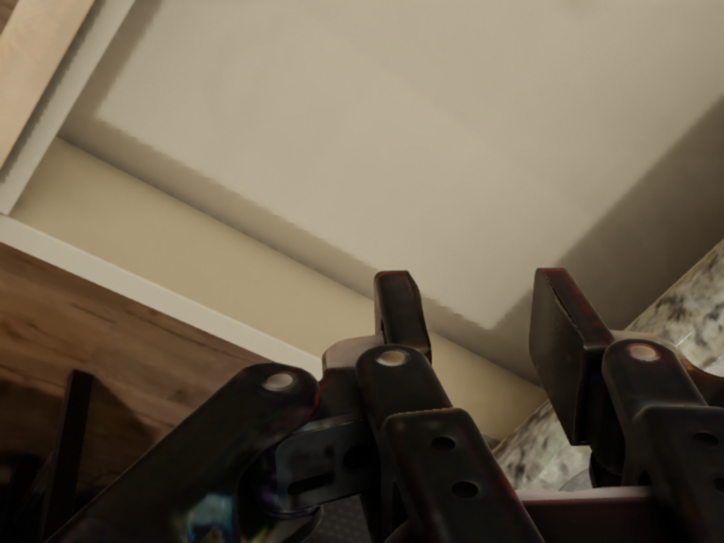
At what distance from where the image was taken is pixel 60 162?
0.338 meters

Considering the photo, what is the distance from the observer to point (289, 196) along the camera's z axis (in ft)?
1.283

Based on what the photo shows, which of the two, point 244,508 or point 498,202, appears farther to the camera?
point 498,202

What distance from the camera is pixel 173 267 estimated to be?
13.13 inches

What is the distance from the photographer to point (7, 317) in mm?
1256

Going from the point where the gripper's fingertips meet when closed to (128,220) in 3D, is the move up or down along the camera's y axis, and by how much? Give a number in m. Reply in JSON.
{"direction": "up", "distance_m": 0.031}

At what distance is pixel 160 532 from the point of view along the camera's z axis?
3.51 inches

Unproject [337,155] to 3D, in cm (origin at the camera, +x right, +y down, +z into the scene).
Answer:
(-1.2, -5.8, 38.2)

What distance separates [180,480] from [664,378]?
0.073m

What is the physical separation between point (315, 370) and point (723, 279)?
0.178 meters

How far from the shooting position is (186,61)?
342mm

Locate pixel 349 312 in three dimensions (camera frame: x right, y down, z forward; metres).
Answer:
(-0.007, 0.022, 0.409)

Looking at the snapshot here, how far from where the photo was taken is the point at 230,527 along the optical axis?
0.341 feet

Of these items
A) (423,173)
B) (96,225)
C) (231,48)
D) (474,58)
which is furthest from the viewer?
(423,173)

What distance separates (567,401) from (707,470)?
5.3 centimetres

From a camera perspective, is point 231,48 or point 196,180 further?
point 196,180

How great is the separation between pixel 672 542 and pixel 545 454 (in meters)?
0.260

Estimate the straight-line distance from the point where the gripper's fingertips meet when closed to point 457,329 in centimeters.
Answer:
29.5

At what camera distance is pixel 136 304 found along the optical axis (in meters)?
1.285

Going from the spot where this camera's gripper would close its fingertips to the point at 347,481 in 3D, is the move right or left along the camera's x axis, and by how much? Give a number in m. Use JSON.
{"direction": "left", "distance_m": 0.026}

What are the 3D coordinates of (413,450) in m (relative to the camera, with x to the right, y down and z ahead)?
(0.006, 0.022, 0.095)

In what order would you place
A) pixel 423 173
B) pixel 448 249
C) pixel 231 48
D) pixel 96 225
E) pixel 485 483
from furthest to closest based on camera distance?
1. pixel 448 249
2. pixel 423 173
3. pixel 231 48
4. pixel 96 225
5. pixel 485 483

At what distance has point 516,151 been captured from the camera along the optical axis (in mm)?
398

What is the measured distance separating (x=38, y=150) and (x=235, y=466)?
209 mm

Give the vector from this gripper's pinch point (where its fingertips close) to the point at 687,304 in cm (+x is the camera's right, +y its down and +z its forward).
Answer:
(10.8, 0.5, 13.9)

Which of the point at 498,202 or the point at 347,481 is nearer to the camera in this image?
the point at 347,481

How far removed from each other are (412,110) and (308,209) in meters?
0.073
